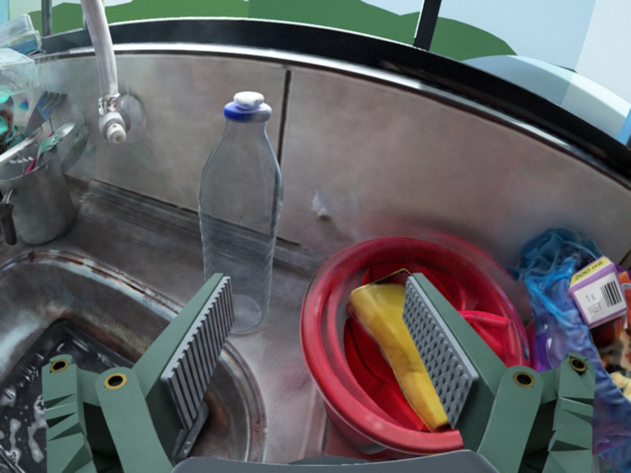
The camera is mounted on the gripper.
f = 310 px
nearest to cam (the small juice carton at x=599, y=280|the slotted spatula at x=36, y=119): the small juice carton
distance from camera to the white tap at x=129, y=108: 0.289m
viewer distance to the spot at pixel x=118, y=259: 0.334m
direct distance the small juice carton at x=599, y=280–the spot at pixel x=347, y=404: 0.183m
line length the slotted spatula at x=36, y=119 to the spot at pixel x=118, y=259: 0.268m
